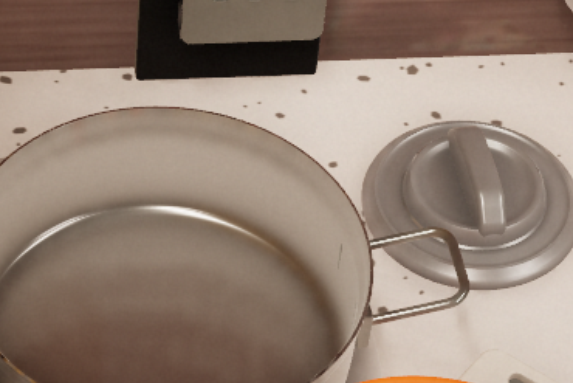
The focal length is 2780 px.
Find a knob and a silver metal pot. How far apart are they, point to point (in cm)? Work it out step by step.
Knob: pixel (535, 220), depth ≈ 69.5 cm
Silver metal pot: pixel (231, 253), depth ≈ 66.6 cm
Gap in the image plane ≈ 7.7 cm
Depth gap = 69.5 − 66.6 = 2.9 cm
Total distance = √(gap in the image plane² + depth gap²) = √(7.7² + 2.9²) = 8.2 cm
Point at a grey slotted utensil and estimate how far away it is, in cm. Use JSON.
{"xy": [267, 16], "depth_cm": 70.0}
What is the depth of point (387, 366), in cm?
67.2
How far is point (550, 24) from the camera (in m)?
0.733
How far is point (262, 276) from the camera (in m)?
0.662
